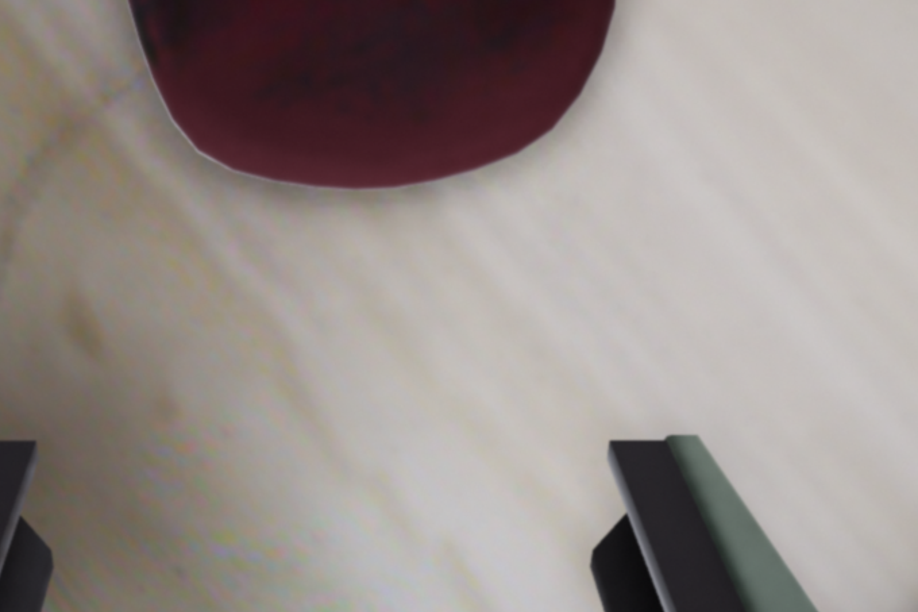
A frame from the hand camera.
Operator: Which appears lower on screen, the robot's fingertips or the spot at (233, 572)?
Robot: The spot at (233, 572).
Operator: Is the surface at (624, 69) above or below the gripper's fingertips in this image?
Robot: Above.
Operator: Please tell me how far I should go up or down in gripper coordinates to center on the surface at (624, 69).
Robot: Up: 41 millimetres.
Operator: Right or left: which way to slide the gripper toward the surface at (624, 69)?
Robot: Right.
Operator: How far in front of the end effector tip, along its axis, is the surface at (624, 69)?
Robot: 49 millimetres.
